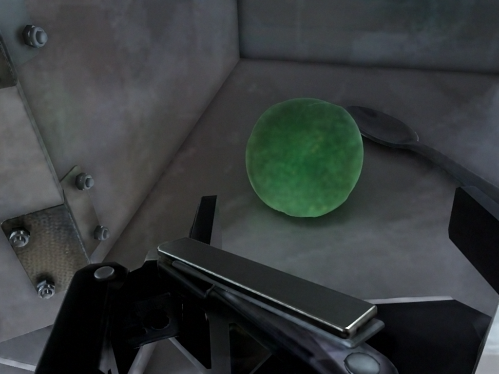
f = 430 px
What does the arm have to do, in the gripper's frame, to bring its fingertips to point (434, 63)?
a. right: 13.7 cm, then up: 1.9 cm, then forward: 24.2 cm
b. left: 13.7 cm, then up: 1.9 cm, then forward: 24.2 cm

a. right: 13.7 cm, then up: 1.9 cm, then forward: 24.2 cm

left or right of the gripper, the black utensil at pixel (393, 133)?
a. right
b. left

a. right

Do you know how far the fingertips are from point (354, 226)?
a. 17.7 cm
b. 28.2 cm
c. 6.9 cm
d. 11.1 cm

c. 6.9 cm

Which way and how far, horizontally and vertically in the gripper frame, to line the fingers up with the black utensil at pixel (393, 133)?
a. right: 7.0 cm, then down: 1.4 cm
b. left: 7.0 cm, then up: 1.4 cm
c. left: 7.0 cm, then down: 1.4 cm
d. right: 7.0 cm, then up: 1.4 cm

a. right: 7.0 cm, then down: 1.4 cm

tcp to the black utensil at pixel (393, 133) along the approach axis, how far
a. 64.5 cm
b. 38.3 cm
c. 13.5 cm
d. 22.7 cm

c. 13.5 cm

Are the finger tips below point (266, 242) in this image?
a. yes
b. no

b. no

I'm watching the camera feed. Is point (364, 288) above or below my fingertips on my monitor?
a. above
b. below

b. below

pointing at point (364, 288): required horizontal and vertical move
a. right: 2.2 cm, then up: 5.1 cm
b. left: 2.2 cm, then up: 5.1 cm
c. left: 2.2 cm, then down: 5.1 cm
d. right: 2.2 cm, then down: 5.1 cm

d. right: 2.2 cm, then down: 5.1 cm

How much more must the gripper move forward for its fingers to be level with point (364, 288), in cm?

0.9 cm

